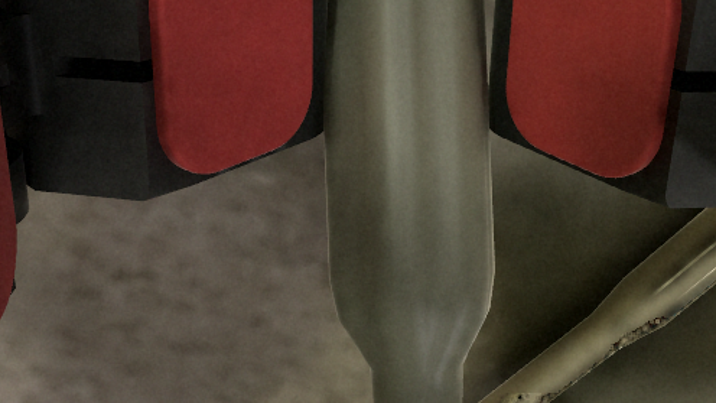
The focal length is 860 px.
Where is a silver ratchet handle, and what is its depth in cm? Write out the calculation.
Pixel: (644, 285)
Endpoints: (609, 293), (644, 336)
Size in the image = √((644 - 609)² + (336 - 293)²) = 55 px
Real size ≈ 1.6 cm
Distance from the camera = focal length × real size / size in the image = 860 × 1.6 / 55 = 25.0 cm
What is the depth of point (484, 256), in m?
0.142
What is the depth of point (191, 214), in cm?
25.1
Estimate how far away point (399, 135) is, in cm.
13.7
